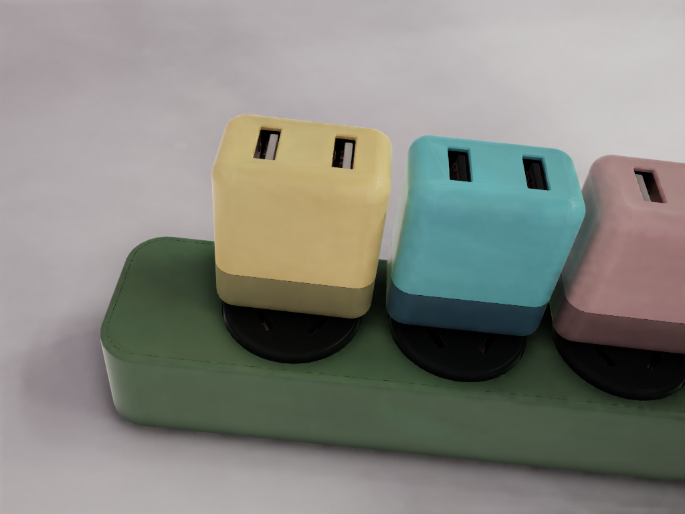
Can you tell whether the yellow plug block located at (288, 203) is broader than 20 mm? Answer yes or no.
yes

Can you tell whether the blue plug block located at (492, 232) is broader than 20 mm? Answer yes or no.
yes

